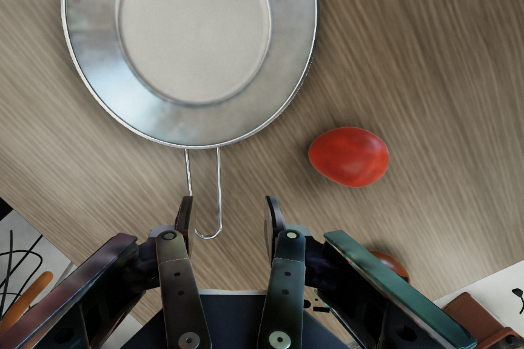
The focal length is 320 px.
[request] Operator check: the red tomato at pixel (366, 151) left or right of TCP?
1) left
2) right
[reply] 2) right
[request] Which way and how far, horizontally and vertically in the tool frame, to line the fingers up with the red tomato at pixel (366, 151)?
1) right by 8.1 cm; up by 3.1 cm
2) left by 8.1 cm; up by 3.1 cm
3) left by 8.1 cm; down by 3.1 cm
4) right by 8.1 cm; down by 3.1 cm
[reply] 1) right by 8.1 cm; up by 3.1 cm
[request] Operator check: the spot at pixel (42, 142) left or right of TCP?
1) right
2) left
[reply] 2) left
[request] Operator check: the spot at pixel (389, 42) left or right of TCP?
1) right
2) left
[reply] 1) right
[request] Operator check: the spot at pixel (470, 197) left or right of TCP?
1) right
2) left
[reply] 1) right
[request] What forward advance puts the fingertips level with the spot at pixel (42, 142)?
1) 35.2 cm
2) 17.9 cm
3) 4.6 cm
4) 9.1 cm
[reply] 3) 4.6 cm
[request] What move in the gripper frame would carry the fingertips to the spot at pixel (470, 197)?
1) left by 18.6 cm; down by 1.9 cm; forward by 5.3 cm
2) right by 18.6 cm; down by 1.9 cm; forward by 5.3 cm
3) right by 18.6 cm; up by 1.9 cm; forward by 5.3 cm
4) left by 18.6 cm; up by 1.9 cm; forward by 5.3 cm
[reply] 2) right by 18.6 cm; down by 1.9 cm; forward by 5.3 cm
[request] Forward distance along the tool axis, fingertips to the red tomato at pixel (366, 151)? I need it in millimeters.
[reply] 14 mm.
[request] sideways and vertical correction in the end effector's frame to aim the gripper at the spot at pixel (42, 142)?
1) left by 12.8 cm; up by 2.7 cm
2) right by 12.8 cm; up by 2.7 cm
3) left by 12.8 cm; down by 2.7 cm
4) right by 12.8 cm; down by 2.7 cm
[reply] 1) left by 12.8 cm; up by 2.7 cm
